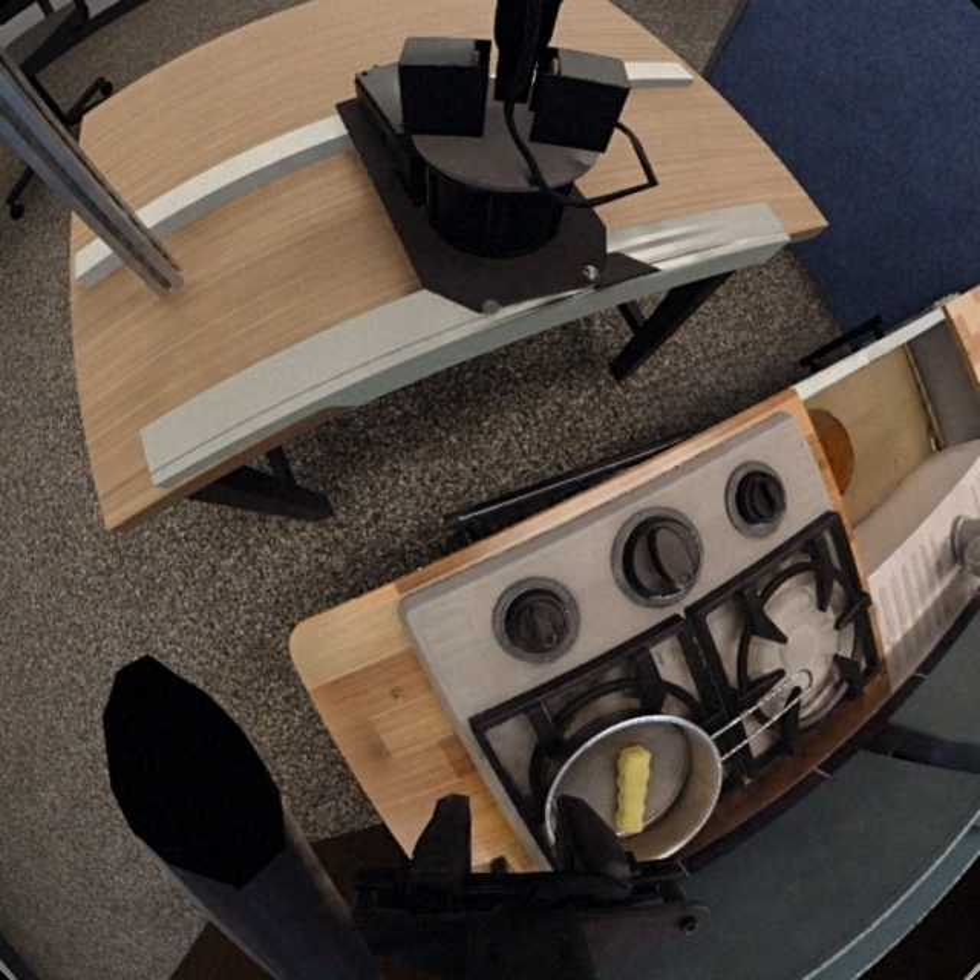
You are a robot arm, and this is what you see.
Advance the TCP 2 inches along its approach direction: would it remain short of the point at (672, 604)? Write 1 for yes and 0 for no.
1
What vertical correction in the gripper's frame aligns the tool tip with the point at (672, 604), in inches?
Up: 2.7 inches.
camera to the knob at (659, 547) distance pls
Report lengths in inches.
9.4 inches.
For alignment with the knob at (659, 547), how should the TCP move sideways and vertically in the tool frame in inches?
Right: 3.2 inches; up: 4.0 inches.
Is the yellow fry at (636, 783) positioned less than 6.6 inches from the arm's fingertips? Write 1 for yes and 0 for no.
1
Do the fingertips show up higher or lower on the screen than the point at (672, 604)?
Lower.
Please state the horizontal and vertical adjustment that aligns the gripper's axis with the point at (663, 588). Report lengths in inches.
Right: 3.4 inches; up: 3.1 inches.
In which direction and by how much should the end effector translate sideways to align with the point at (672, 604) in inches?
Right: 3.8 inches.
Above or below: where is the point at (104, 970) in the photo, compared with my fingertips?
Below.
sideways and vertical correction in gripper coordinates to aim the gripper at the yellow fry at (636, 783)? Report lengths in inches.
Right: 2.7 inches; down: 1.0 inches.
